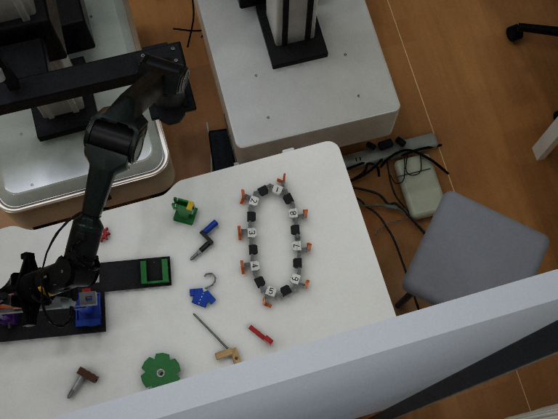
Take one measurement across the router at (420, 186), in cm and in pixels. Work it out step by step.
Physical size ≈ 21.0 cm
Opposite edges: (410, 157), (430, 215)
Apparent size = √((430 − 410)² + (215 − 157)²) = 61 px
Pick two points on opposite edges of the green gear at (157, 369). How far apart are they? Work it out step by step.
Physical size ≈ 8.4 cm
Opposite edges: (141, 374), (178, 363)
Apparent size = √((178 − 141)² + (374 − 363)²) = 39 px
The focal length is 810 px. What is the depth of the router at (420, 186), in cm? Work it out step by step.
Distance = focal length × physical size ÷ apparent size = 810 × 21.0 ÷ 61 = 278.9 cm
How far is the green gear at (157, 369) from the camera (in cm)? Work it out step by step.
Distance = focal length × physical size ÷ apparent size = 810 × 8.4 ÷ 39 = 174.5 cm
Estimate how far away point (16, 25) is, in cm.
183.3
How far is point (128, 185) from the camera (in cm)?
234.3
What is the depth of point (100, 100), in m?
2.373
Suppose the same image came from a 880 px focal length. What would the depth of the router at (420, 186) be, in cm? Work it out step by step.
Distance = focal length × physical size ÷ apparent size = 880 × 21.0 ÷ 61 = 303.0 cm
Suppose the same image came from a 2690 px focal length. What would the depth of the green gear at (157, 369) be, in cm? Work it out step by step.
Distance = focal length × physical size ÷ apparent size = 2690 × 8.4 ÷ 39 = 579.4 cm
